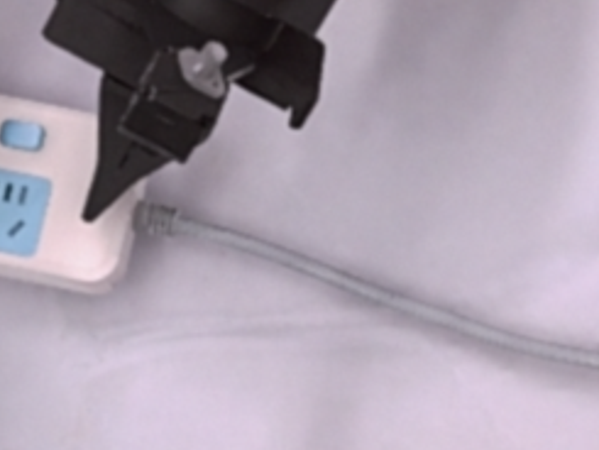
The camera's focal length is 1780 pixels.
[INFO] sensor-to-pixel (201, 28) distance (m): 0.65
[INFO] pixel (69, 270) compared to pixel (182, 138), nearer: pixel (182, 138)
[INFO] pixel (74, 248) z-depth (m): 0.73
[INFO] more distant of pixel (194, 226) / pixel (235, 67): pixel (194, 226)
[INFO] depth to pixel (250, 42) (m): 0.66
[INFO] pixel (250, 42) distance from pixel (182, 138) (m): 0.08
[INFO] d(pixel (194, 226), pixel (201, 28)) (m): 0.12
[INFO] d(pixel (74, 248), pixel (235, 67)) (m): 0.13
